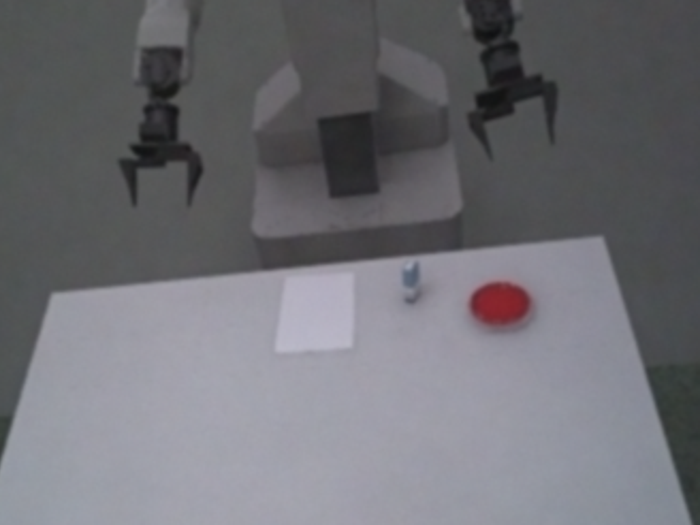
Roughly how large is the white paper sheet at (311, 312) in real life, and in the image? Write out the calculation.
True span ≈ 10.3 cm
Endpoints: (279, 312), (354, 312)
Apparent span = 354 - 279 = 75 px
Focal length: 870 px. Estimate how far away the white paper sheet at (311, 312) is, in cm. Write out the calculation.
Distance from the camera = focal length * true span / apparent span = 870 * 10.3 / 75 = 119.5 cm
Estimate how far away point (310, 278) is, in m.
1.230
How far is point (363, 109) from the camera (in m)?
1.898
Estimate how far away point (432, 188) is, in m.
2.057
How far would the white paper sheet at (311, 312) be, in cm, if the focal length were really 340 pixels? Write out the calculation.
Distance from the camera = focal length * true span / apparent span = 340 * 10.3 / 75 = 46.7 cm
